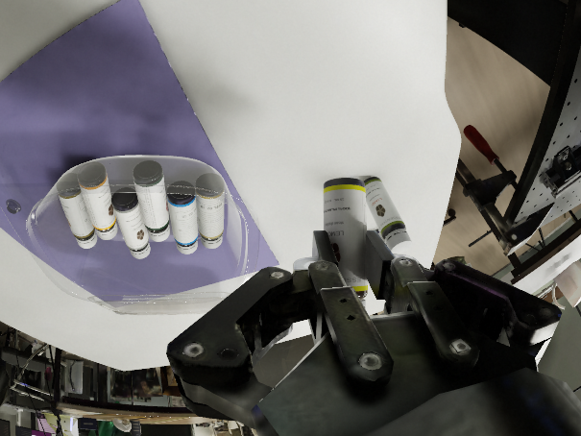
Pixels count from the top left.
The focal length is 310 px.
### Could you estimate how far the white bottle at x=376, y=206 is from the camera in cm? A rough figure will do.
28

### The surface at x=69, y=330 or the surface at x=318, y=185, which one's closer?
surface at x=318, y=185

### What's the depth of the surface at x=229, y=154 in this frame in cm? A rough figure will do.
24

### depth from camera for the surface at x=455, y=314
Measure in cm. A rough figure will do.
8

### From the camera, how far is the surface at x=421, y=336 in cm? A rough figure will do.
8

### Measure how much further back the surface at x=296, y=53 is relative to the surface at x=364, y=396. Measure in cm. A rough figure will do.
12

### Quick check: how far is the surface at x=455, y=314 from the white bottle at x=376, y=206 in cm? A rough figure will do.
20

